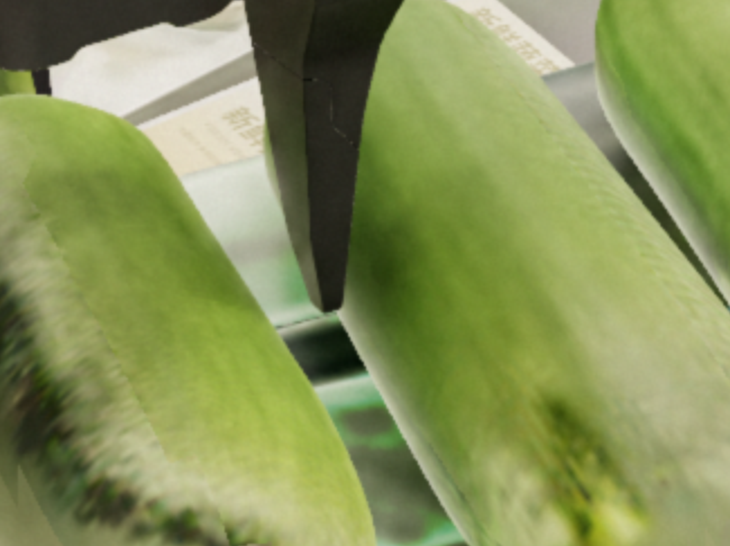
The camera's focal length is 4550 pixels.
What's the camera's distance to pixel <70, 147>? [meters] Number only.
0.915
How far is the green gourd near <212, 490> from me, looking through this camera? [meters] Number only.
0.825
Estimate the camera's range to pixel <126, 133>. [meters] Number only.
0.932
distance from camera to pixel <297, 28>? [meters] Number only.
0.869
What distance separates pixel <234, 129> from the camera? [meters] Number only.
1.191
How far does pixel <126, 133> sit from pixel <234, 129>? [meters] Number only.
0.260
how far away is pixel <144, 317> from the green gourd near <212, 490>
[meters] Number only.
0.052
